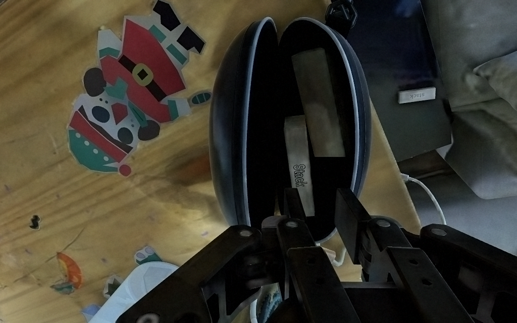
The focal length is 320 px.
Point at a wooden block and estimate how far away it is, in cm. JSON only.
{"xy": [300, 163], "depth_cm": 22.5}
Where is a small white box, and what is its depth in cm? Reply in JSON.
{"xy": [430, 95], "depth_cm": 71.6}
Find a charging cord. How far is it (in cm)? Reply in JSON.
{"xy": [405, 177], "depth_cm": 40.1}
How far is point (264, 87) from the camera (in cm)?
23.5
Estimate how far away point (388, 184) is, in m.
0.256
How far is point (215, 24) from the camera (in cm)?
22.5
